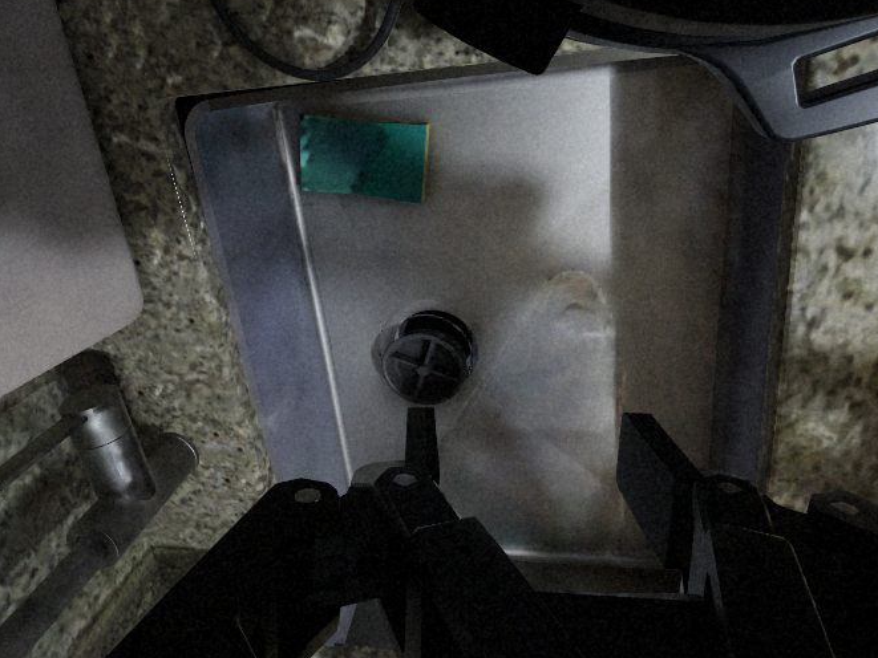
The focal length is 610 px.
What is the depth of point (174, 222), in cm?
43.2
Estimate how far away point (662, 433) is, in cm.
15.0
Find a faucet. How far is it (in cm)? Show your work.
Pixel: (137, 479)
Endpoints: (74, 448), (155, 516)
Apparent span = sqrt((155 - 74)^2 + (516 - 448)^2) = 106 px
Physical span ≈ 7.8 cm
Distance = focal length * physical span / apparent span = 610 * 7.8 / 106 = 44.9 cm
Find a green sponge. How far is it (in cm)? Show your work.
Pixel: (380, 145)
Endpoints: (300, 151), (427, 163)
Apparent span = sqrt((427 - 300)^2 + (163 - 151)^2) = 128 px
Physical span ≈ 11.4 cm
Distance = focal length * physical span / apparent span = 610 * 11.4 / 128 = 54.3 cm
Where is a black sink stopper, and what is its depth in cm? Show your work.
Pixel: (415, 364)
Endpoints: (381, 366), (467, 366)
Apparent span = 467 - 381 = 86 px
Physical span ≈ 8.5 cm
Distance = focal length * physical span / apparent span = 610 * 8.5 / 86 = 60.3 cm
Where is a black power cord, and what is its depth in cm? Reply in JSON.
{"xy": [234, 31], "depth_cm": 36.6}
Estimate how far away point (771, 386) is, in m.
0.407
